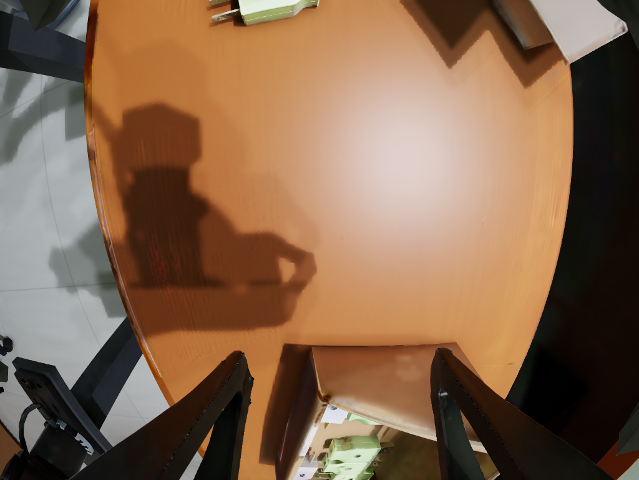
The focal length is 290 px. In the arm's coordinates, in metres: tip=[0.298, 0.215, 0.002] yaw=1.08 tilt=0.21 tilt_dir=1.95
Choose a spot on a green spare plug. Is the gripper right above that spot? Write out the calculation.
Green spare plug: pixel (365, 450)
Going straight down, the gripper lands at: (318, 265)
Gap right in the picture: about 0.033 m
Gap up in the picture: about -0.175 m
Picture right, in the arm's axes = (cos(yaw), sin(yaw)) = (cos(1.08), sin(1.08)) = (0.471, 0.882)
Picture up, in the arm's axes = (-sin(yaw), cos(yaw)) = (-0.882, 0.471)
Move = gap right * picture right + gap up * picture up = 0.033 * (0.471, 0.882) + (-0.175) * (-0.882, 0.471) = (0.170, -0.053) m
Goal = tip + move = (0.298, 0.215) + (0.170, -0.053) = (0.468, 0.162) m
Length of the move = sqrt(0.170^2 + (-0.053)^2) = 0.178 m
Lined up (within 0.02 m)? 0.178 >= 0.02, so no
